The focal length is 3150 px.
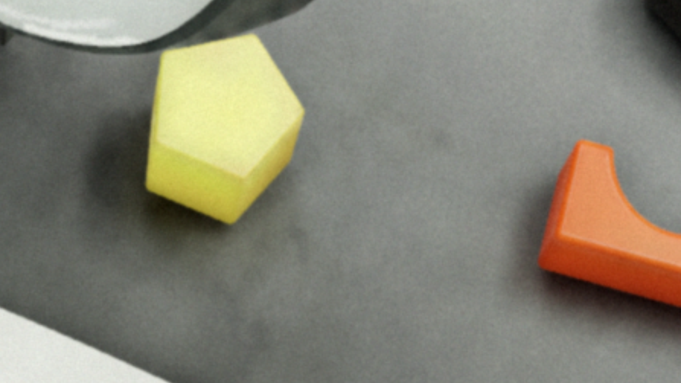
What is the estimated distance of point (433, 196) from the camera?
87.1 cm

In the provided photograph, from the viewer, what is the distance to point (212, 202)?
0.849m

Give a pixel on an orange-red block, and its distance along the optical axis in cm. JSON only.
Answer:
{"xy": [610, 257], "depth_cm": 84.3}

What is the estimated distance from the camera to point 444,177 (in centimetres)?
87.3

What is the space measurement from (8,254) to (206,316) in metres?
0.056

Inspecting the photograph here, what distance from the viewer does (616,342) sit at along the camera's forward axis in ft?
2.833

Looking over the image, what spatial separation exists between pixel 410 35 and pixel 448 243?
0.201ft

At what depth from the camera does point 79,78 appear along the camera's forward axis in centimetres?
87.0

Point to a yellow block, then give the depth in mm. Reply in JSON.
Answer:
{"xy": [229, 86], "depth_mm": 831}

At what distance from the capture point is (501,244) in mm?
869

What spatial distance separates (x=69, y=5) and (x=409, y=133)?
1.216 ft

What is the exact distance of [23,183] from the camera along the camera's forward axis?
0.859 meters

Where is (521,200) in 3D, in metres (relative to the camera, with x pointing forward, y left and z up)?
(0.873, -0.050, -0.003)

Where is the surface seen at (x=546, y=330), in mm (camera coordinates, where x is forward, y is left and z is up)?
(862, -56, -38)

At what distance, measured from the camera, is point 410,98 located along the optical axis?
0.879 m

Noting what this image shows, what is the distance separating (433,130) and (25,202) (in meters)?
0.115
